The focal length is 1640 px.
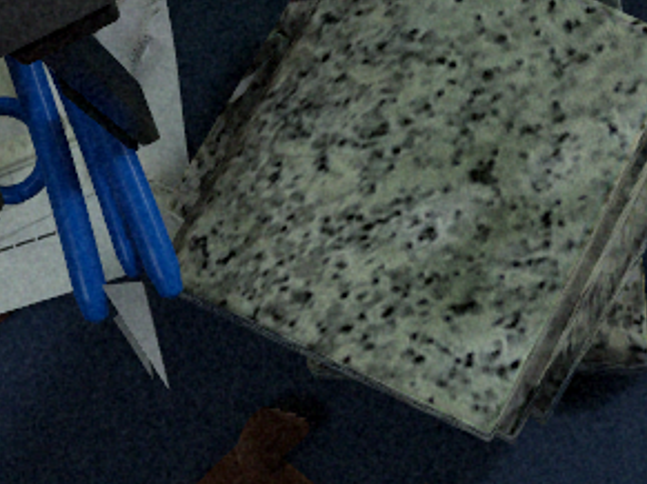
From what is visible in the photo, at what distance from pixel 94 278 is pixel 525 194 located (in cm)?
13.4

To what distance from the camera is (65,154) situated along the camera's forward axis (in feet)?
1.55

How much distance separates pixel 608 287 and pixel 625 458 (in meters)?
0.07

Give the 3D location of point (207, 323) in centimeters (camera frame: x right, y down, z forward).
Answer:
(-4.2, 2.9, 59.1)

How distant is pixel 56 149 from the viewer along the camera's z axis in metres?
0.47

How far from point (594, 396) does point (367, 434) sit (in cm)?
8.0

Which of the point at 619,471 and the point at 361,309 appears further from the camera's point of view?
the point at 619,471

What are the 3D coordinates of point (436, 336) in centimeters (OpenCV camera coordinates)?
(3.4, 2.8, 49.4)

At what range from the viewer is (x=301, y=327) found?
50.0 centimetres

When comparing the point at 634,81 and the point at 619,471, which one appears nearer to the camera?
the point at 634,81

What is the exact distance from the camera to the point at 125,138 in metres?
0.46

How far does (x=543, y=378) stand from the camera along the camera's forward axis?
0.52 metres

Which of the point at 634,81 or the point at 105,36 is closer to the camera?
the point at 634,81

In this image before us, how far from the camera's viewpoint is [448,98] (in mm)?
514

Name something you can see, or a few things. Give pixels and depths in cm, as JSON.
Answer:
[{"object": "blue thread snips", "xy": [130, 303], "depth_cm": 47.0}]

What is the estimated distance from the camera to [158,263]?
46.5 cm

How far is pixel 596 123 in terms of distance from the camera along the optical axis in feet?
1.66

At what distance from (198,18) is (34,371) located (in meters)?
0.15
